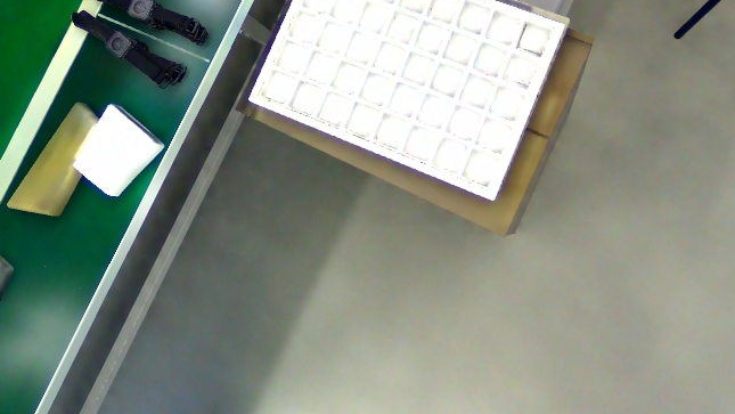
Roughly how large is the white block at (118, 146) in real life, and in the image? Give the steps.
True size ~ 12.3 cm
Endpoints: (90, 180), (138, 123)
Size in pixels = sqrt((138 - 90)**2 + (180 - 123)**2) = 75 px
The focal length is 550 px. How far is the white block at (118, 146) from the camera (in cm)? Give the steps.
Depth = focal length * true size / size in pixels = 550 * 12.3 / 75 = 90.2 cm
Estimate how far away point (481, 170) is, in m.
0.957
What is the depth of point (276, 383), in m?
1.612
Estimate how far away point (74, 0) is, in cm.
100.3
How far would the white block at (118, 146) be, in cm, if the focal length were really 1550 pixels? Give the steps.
Depth = focal length * true size / size in pixels = 1550 * 12.3 / 75 = 254.2 cm
